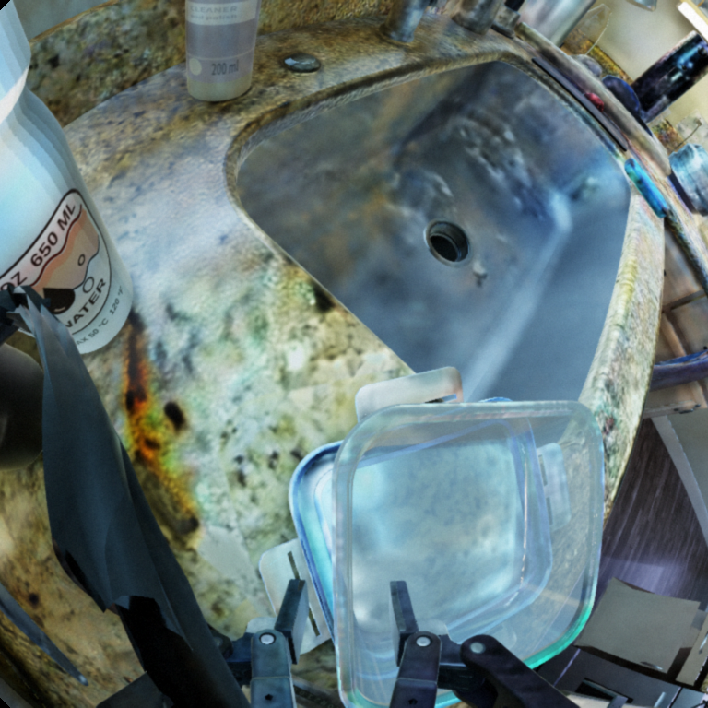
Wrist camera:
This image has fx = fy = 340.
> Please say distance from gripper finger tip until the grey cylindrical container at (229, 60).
36.5 cm
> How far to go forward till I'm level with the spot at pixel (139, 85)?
7.6 cm
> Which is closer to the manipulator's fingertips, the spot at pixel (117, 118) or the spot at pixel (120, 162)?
the spot at pixel (120, 162)
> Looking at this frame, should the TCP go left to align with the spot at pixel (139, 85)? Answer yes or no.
yes
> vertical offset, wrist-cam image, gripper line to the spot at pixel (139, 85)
37.2 cm up
